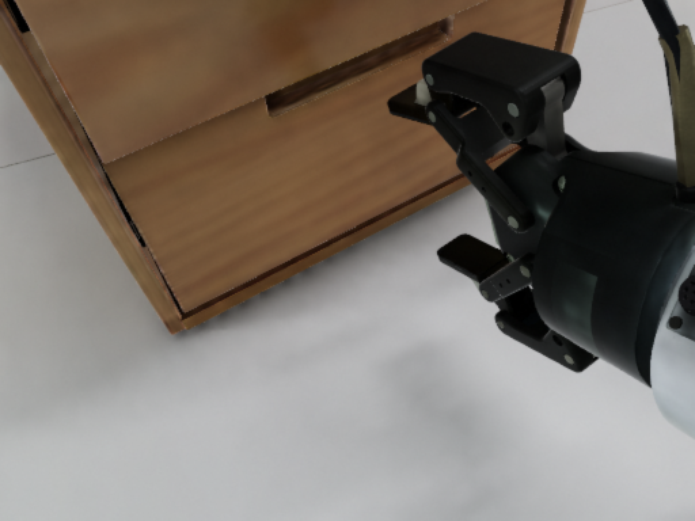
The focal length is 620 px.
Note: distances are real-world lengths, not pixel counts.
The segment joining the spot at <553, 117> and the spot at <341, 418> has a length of 24.0 cm.
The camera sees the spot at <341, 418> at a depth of 39.0 cm.
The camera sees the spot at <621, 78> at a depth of 55.3 cm.
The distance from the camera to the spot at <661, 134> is 51.0 cm.
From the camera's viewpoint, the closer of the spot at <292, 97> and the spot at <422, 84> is the spot at <422, 84>.
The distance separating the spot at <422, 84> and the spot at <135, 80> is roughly 12.6 cm.
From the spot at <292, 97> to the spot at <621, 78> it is 35.0 cm.
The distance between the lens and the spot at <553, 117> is 22.0 cm.
